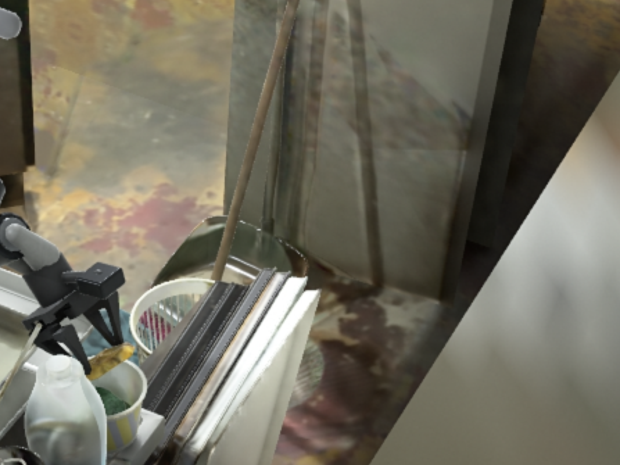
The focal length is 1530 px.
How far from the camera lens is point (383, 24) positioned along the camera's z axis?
297.7cm

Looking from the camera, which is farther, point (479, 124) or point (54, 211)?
point (54, 211)

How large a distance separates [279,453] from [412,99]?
74.6 centimetres

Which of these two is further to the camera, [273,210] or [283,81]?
[273,210]

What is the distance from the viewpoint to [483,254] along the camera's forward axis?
3.494 meters

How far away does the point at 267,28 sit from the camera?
3076 mm

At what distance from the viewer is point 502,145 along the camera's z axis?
3338 mm

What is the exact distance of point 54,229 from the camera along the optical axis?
3.444m

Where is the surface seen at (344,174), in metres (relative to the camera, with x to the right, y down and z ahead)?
(0.073, -0.122, 3.227)

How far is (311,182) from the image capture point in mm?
3271

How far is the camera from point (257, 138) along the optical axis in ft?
9.736

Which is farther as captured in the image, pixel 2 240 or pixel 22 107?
pixel 22 107

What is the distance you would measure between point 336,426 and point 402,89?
2.238 feet

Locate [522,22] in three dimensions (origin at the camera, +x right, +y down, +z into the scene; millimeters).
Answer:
(432, -427, 3148)

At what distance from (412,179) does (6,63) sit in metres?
0.885

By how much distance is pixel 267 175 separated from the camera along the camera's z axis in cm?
320.6

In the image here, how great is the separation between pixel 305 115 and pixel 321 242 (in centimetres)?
32.5
